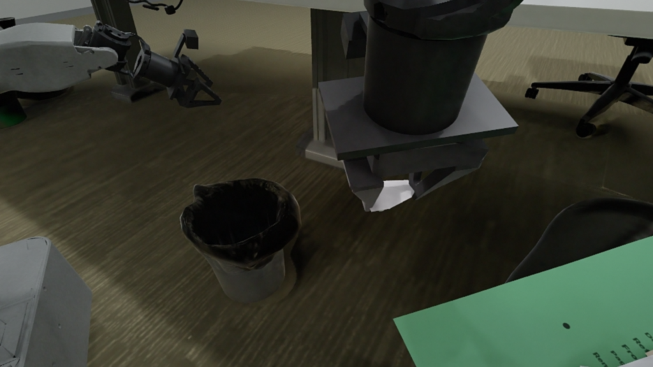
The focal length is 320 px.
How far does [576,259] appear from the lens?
32.7cm

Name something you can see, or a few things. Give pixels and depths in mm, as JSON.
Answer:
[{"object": "bin", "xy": [261, 211], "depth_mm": 855}, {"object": "office chair", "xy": [622, 85], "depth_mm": 1506}]

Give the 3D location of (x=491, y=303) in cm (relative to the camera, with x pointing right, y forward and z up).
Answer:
(13.9, 27.3, -10.2)

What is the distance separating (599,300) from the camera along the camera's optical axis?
0.271m

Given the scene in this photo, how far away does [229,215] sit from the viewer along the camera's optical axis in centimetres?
85.3

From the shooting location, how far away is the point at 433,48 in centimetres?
13.7

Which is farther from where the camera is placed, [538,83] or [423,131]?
[538,83]

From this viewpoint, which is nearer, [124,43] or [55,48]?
[55,48]

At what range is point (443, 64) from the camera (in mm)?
143

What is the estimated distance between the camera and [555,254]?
336 millimetres

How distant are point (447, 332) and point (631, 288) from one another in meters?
0.170

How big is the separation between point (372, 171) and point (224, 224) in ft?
2.394

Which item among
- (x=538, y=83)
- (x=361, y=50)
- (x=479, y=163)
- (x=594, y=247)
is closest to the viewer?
(x=479, y=163)

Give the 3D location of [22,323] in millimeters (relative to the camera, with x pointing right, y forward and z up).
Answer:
(-518, 551, -240)

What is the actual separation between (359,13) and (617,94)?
1807 mm

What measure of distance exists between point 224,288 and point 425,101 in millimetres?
796

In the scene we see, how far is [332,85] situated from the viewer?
0.680 feet

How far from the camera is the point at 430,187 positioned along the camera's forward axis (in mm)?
236
